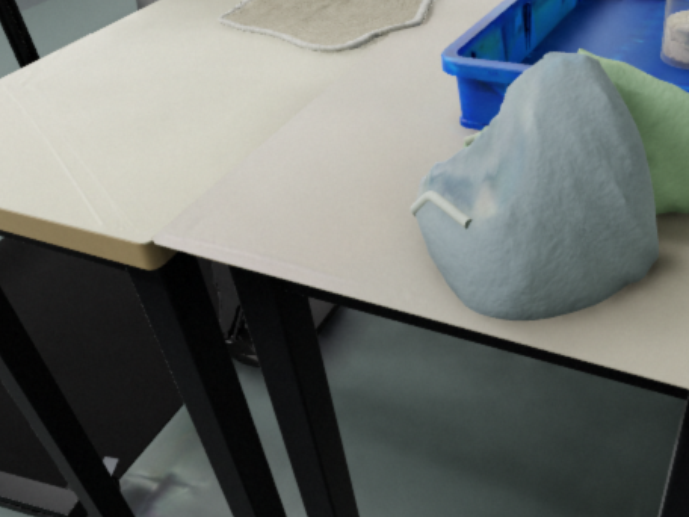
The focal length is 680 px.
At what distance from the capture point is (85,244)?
52.7cm

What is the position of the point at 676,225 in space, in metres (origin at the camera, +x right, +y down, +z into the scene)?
(0.210, -0.021, 0.416)

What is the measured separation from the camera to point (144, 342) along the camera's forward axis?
1567 millimetres

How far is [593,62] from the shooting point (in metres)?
0.375

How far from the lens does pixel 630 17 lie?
2.261 feet

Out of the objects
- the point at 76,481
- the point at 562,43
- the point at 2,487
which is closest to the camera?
the point at 562,43

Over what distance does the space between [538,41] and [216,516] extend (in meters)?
0.940

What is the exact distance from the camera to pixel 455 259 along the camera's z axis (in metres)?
0.384

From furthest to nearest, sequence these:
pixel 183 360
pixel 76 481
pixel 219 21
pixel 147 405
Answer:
pixel 147 405, pixel 76 481, pixel 219 21, pixel 183 360

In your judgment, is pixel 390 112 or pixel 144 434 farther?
pixel 144 434

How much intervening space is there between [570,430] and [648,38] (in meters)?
0.784

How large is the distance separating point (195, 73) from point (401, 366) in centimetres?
83.0

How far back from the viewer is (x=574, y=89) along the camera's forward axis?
0.366m

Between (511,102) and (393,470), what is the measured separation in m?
0.939

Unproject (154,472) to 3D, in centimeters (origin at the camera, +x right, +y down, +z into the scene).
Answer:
(-34.6, 39.2, 128.6)

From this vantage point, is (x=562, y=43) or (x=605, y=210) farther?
(x=562, y=43)

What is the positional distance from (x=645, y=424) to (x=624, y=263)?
95.9 centimetres

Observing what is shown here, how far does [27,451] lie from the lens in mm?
1369

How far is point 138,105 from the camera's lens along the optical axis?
27.06 inches

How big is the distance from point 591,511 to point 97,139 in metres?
0.930

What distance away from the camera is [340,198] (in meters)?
0.497

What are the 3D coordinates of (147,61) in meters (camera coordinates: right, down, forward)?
(-0.225, -0.226, 0.785)

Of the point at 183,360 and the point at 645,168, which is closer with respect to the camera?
the point at 645,168
